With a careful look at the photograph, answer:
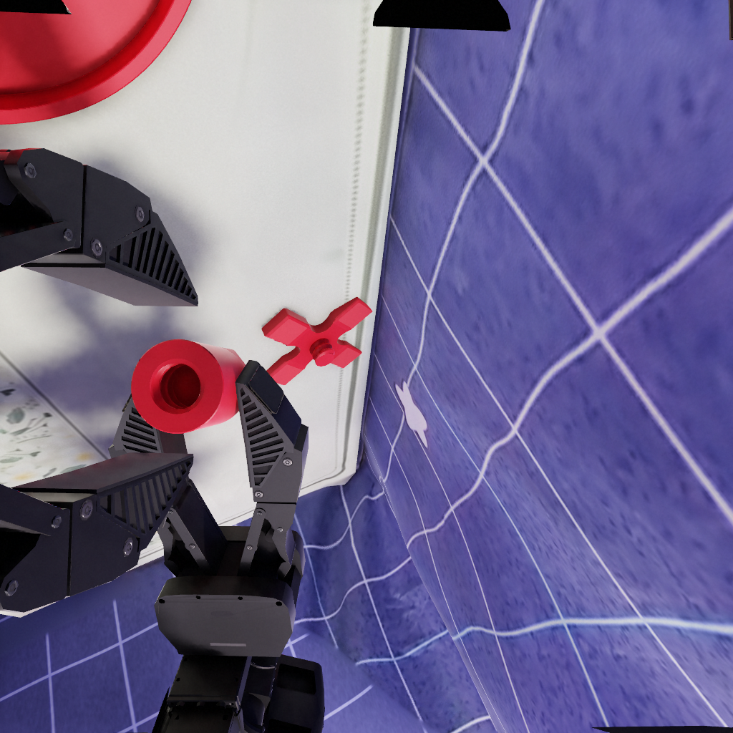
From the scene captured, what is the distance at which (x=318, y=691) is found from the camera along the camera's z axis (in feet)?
1.271

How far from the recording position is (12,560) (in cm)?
10.1

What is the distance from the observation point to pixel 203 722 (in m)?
0.267

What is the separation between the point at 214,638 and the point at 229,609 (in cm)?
2.8

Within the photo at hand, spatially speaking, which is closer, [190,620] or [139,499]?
[139,499]

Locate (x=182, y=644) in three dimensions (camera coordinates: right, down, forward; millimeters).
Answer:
(-113, 171, 284)

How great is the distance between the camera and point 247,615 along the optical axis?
27.1 cm

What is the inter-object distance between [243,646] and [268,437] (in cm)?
14.5

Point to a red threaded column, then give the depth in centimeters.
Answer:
(166, 399), 21.7 centimeters

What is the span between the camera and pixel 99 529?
0.130 m

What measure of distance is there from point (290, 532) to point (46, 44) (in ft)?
0.890

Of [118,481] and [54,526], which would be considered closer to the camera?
[54,526]

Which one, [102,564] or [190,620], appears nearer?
[102,564]

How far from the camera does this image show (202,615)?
0.893 ft

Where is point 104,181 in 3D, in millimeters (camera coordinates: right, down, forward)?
(-74, -52, 130)

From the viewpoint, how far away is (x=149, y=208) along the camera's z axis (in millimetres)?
156

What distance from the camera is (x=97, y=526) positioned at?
0.423 feet
